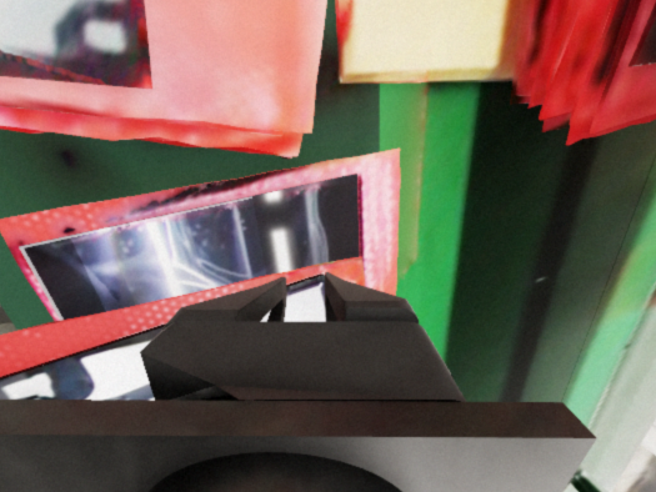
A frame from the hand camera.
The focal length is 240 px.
Input: Given the point at (409,25) and the point at (305,296), return the one farther from the camera. Answer in a sentence.
Output: The point at (409,25), it's more distant.
Input: How far does the point at (409,25) sit from the point at (579,116)? Tell me briefly.
Output: Around 17.0 centimetres, point to point.
Input: How far into the scene is the point at (579,116), counting from the camera? Answer in a sentence.
Output: It's 19.6 centimetres away.
Input: Guess how far the point at (196,94) is from the lens. Tell me briefly.
Output: 12.7 centimetres, roughly.
Input: What's the z-distance of the point at (8,377) from the camera? Answer in a sentence.
Output: I'd estimate 15.0 centimetres.
Input: is the point at (332,417) nearer to camera compared to the point at (549,76)
Yes or no?
Output: yes
Input: Now find how far the point at (196,94) is from the point at (305,296). Tell me briefly.
Output: approx 14.9 centimetres
